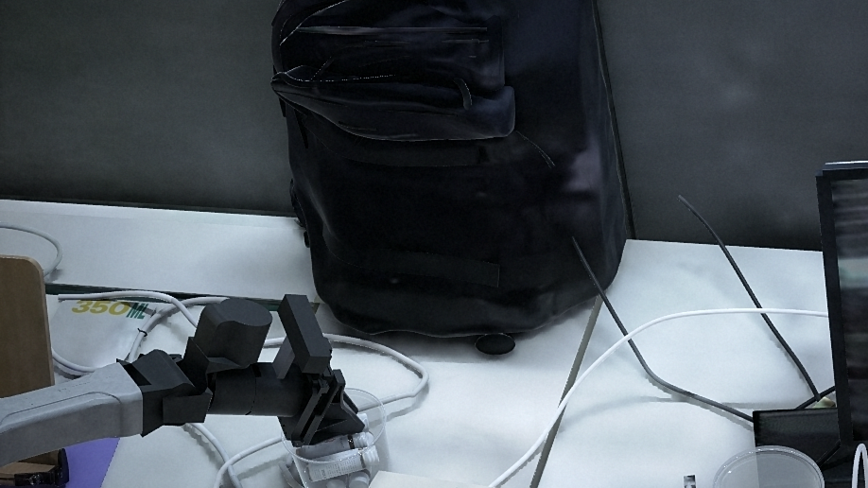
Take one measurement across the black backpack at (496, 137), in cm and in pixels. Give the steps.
Physical size ≈ 39.2 cm
Opposite edges: (291, 170), (610, 119)
Size in pixels = sqrt((610 - 291)^2 + (170 - 119)^2) = 323 px
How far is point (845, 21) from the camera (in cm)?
271.2
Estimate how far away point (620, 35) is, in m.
2.811
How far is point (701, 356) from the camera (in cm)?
282.0
